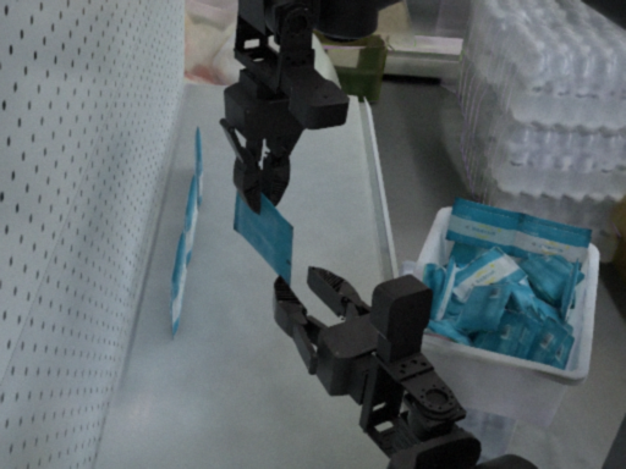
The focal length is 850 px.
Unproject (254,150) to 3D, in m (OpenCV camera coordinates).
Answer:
(-0.065, -0.094, 0.953)

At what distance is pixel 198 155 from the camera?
49.72 inches

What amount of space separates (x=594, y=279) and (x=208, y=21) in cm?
163.3

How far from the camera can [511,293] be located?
150.1 centimetres

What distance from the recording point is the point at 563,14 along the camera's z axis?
2.534 metres

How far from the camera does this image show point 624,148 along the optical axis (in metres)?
2.359

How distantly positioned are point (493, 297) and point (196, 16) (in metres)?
1.625

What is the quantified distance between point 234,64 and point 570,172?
105.3 cm

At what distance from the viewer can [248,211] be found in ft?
3.378

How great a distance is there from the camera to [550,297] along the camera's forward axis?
158.0 cm

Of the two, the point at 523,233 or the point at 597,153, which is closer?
the point at 523,233

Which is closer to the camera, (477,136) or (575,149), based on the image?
(575,149)

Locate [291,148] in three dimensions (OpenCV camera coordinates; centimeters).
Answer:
(-2.5, -9.9, 97.7)

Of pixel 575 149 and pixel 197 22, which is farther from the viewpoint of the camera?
pixel 197 22

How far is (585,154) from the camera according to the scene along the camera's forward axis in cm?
235.5

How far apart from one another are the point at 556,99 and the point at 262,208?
151.5 cm

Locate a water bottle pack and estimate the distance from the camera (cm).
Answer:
(544, 78), 225.7 cm

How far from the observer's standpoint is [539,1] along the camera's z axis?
8.292 ft
